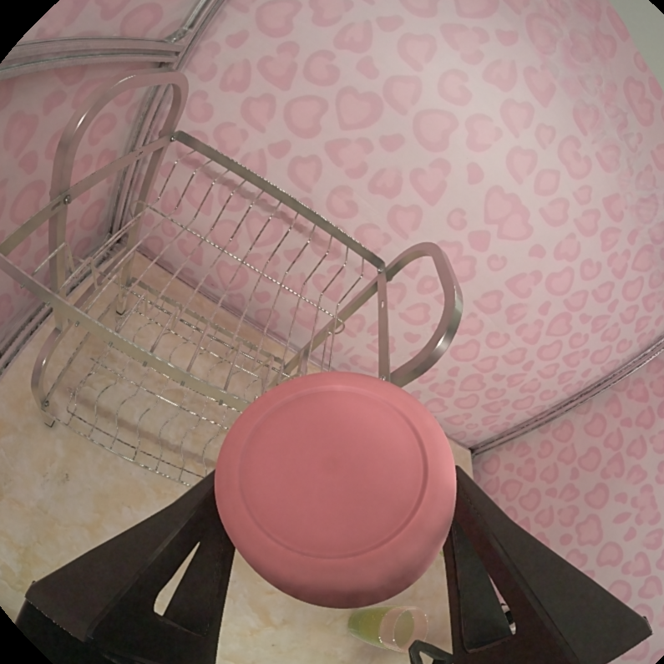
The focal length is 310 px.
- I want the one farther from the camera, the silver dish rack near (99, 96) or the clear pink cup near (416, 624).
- The clear pink cup
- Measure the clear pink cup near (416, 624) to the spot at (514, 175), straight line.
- 75.9 cm
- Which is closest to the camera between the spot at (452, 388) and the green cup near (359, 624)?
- The green cup near (359, 624)
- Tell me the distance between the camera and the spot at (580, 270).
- 46.7 cm
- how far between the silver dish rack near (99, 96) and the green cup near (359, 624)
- 68.6 cm
